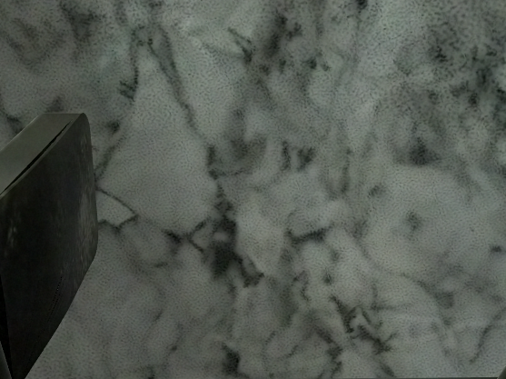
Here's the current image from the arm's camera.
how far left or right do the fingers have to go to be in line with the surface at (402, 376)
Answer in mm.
right by 24 millimeters
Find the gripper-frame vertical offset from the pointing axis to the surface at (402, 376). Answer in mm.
down by 196 millimeters
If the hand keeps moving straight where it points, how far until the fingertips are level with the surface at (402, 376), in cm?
25.1 centimeters
